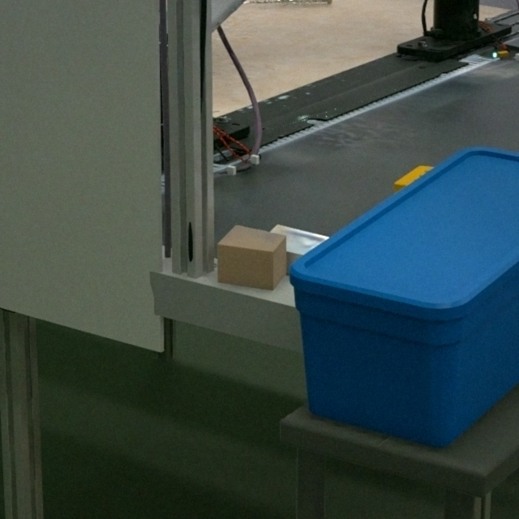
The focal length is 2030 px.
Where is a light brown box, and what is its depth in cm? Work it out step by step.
Pixel: (257, 269)
Edges: (217, 252), (286, 262)
Span in pixels = √((286 - 217)² + (262 - 252)²) = 70 px
Actual span ≈ 6.8 cm
Depth = focal length · actual span / span in pixels = 2030 · 6.8 / 70 = 197.2 cm
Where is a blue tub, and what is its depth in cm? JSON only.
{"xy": [405, 274], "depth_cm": 159.6}
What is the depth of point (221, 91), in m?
2.57
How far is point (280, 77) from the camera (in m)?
2.63
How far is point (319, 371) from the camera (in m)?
1.63
